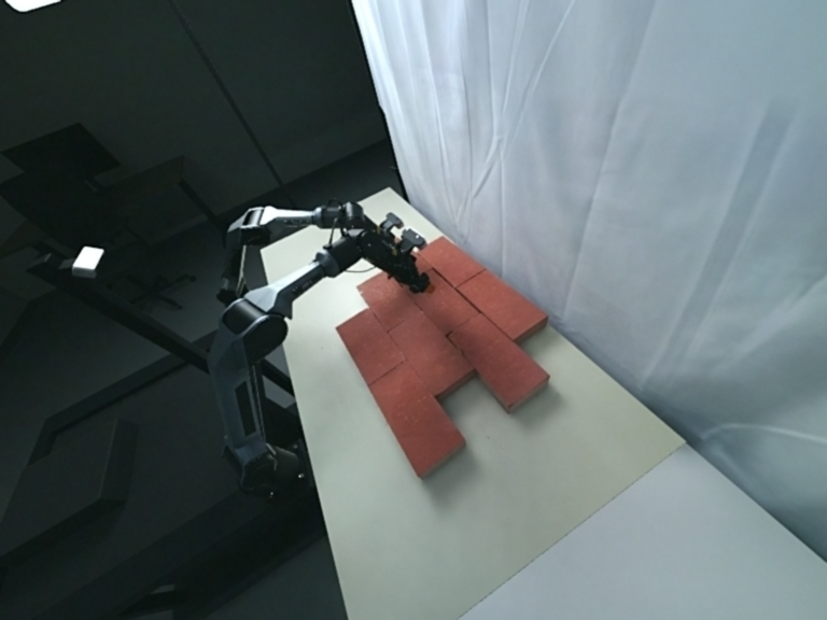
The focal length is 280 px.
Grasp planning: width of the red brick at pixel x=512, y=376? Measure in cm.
Roughly 12 cm

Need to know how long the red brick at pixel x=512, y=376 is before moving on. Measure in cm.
Roughly 24 cm

